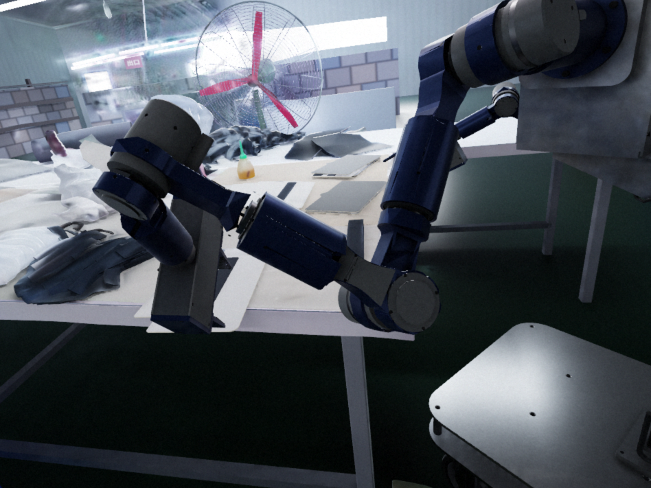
Operator: I want to know how far the fan located at x=219, y=87 is from the camera. Use centimetres.
Robot: About 224.4 cm
Operator: Which is the closer of the two, pixel x=540, y=421 or the dark grey panel located at x=349, y=166?
Robot: Pixel x=540, y=421
Operator: Camera-to-pixel x=16, y=256 range, in centimetres?
Robot: About 93.9 cm
Operator: How far does the camera sit from pixel x=281, y=261, in centimetres?
Robot: About 35.7 cm
Operator: From where the camera stands, is pixel x=132, y=154 or pixel x=632, y=162 closer?
Robot: Pixel x=132, y=154
Operator: How far does pixel x=511, y=45 lie from the point of view of this shot, in centimetres?
Robot: About 43.1 cm
Operator: If I'm looking through this camera, how far away is pixel x=471, y=45, in centimetres?
Robot: About 45.7 cm
